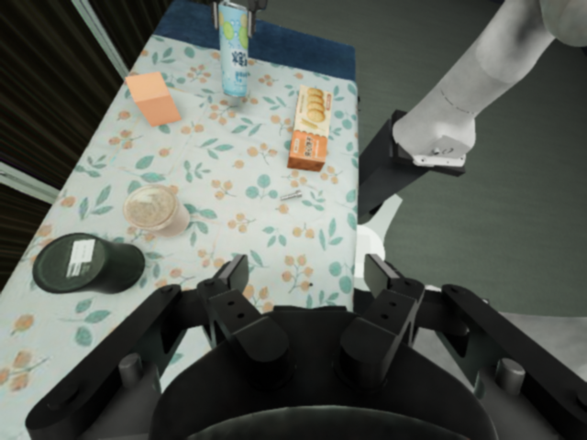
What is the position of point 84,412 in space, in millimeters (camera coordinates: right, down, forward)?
(-51, 47, 48)

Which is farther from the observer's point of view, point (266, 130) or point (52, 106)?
point (52, 106)

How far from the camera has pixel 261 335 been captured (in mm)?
58

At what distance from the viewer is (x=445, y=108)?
428 mm

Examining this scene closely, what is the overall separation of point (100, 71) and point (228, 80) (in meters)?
0.70

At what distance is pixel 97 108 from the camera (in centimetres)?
78.0

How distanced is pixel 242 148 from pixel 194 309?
446 millimetres

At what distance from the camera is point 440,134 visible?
0.46 meters

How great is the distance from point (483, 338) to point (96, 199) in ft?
1.84

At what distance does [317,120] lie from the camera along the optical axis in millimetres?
486

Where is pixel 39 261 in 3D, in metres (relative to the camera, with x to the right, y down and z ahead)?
(-0.337, 0.055, 0.261)

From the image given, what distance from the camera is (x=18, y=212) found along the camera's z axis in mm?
681

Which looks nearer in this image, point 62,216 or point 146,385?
point 146,385

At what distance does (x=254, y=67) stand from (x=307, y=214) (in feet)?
1.54

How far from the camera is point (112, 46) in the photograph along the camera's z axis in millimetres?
711

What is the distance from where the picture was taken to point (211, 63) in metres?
0.55
